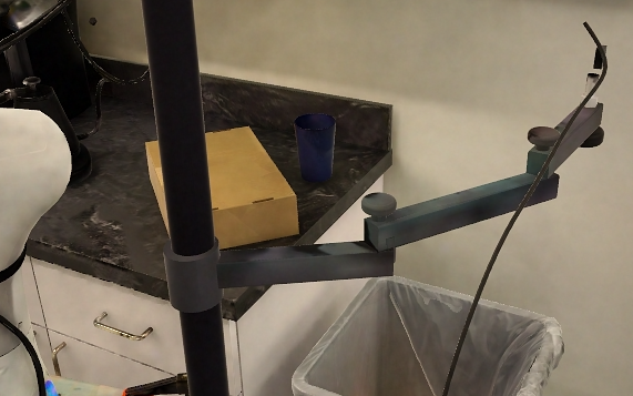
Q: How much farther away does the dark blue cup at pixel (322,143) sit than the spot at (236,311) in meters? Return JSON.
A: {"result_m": 0.29}
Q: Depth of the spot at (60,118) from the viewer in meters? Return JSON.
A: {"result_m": 1.61}
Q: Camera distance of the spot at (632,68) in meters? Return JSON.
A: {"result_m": 1.42}
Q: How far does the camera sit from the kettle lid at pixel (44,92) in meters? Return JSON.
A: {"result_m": 1.58}
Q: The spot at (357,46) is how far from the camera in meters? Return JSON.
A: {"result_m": 1.66}
